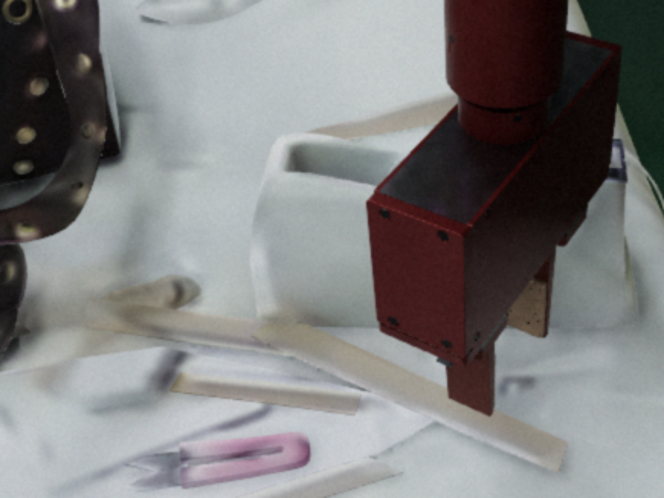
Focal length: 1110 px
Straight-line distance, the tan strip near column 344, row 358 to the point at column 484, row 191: 246 mm.
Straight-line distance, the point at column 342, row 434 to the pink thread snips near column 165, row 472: 96 mm.
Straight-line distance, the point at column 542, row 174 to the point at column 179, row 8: 560 mm.
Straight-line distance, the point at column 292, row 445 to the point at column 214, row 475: 43 mm.
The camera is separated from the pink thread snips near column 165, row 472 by 596 mm.
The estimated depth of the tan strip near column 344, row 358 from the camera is 644 mm.
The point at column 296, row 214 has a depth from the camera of 626 mm.
